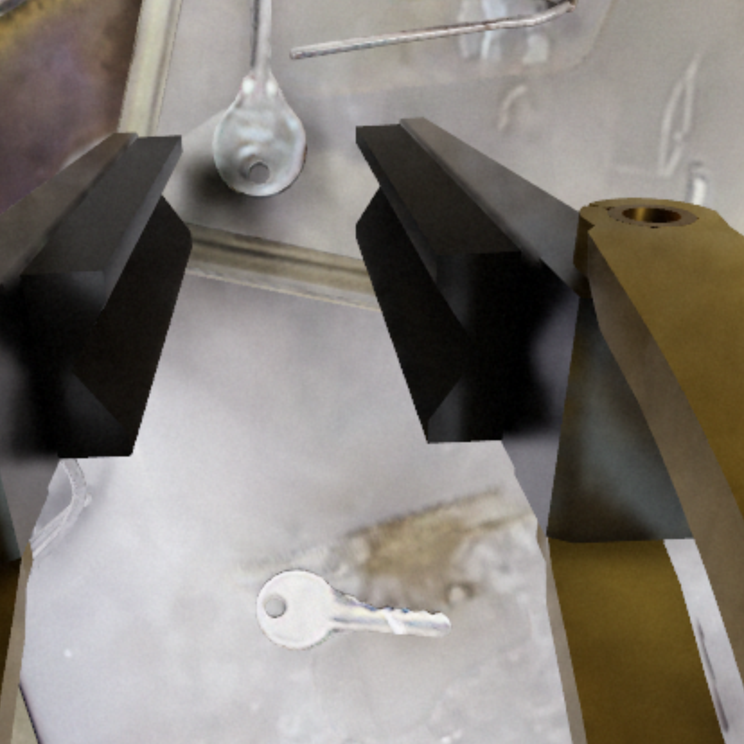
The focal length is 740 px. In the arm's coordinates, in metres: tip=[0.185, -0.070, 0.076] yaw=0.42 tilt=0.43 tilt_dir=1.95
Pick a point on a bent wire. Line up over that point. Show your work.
Bent wire: at (399, 36)
Going straight down, the gripper lands at: (270, 222)
Gap right in the image ≈ 0.031 m
Gap up in the image ≈ 0.040 m
Image right, in the arm's axes = (cos(yaw), sin(yaw)) = (cos(0.42), sin(0.42)) = (0.913, 0.408)
Image up, in the arm's axes = (-sin(yaw), cos(yaw)) = (-0.408, 0.913)
Move = gap right × image right + gap up × image up = 0.031 × (0.913, 0.408) + 0.040 × (-0.408, 0.913) = (0.012, 0.049) m
Target = tip + move = (0.185, -0.070) + (0.012, 0.049) = (0.197, -0.021) m
Length of the move = √(0.012² + 0.049²) = 0.050 m
Already lined up (within 0.02 m)? 0.050 ≥ 0.02, so no
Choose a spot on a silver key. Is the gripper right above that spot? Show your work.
Silver key: at (315, 608)
Going straight down, the gripper lands at: (270, 222)
Gap right in the image ≈ 0.008 m
Gap up in the image ≈ -0.103 m
Image right, in the arm's axes = (cos(yaw), sin(yaw)) = (cos(0.42), sin(0.42)) = (0.913, 0.408)
Image up, in the arm's axes = (-sin(yaw), cos(yaw)) = (-0.408, 0.913)
Move = gap right × image right + gap up × image up = 0.008 × (0.913, 0.408) + (-0.103) × (-0.408, 0.913) = (0.049, -0.091) m
Target = tip + move = (0.185, -0.070) + (0.049, -0.091) = (0.234, -0.161) m
Length of the move = √(0.049² + (-0.091)²) = 0.103 m
Lined up (within 0.02 m)? 0.103 ≥ 0.02, so no
